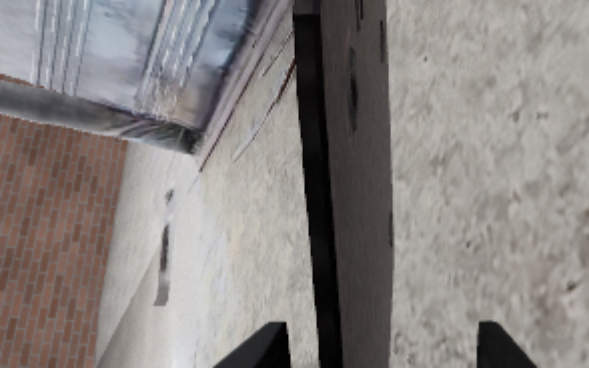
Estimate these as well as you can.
At what distance from the camera does pixel x=259, y=341 appear? Answer: It's roughly 105 mm from the lens.
Between pixel x=585, y=31 and pixel x=463, y=317, which is further from where the shot was taken? Answer: Pixel x=463, y=317 sits farther back.
What depth would a depth sensor at the camera report for pixel x=401, y=99? Answer: 1423 mm or so.
depth from camera for pixel x=563, y=295 Answer: Around 843 mm.
